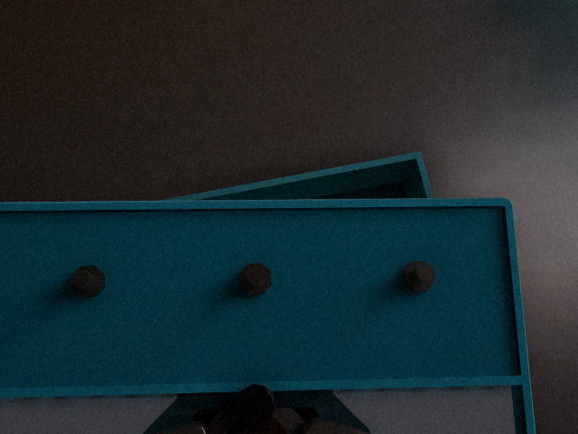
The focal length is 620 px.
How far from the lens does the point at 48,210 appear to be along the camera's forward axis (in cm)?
11.1

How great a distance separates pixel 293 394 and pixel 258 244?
0.088 ft

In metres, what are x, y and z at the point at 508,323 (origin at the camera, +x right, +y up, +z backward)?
(0.039, -0.019, -0.109)

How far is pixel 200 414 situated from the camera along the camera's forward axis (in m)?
0.10

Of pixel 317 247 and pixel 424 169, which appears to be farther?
pixel 424 169

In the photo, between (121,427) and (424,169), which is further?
(424,169)

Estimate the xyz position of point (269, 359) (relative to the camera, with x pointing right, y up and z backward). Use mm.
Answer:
(-3, -25, -107)

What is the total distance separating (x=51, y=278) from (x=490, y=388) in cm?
7.9

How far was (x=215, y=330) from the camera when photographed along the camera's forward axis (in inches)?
4.24

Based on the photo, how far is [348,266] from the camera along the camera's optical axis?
0.11 m

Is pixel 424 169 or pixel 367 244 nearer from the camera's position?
pixel 367 244

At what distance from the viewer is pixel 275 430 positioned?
0.10m

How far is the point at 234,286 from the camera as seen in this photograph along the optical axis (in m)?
0.11

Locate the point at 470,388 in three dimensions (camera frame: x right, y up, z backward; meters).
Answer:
(0.031, -0.030, -0.106)

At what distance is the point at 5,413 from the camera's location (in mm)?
104

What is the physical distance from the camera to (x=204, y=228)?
0.367 feet

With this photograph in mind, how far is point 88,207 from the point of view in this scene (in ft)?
0.36

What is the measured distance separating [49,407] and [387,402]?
57 millimetres

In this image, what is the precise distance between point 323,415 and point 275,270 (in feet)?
0.09

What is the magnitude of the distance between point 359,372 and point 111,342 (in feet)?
0.14

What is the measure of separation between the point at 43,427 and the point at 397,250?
2.64 inches
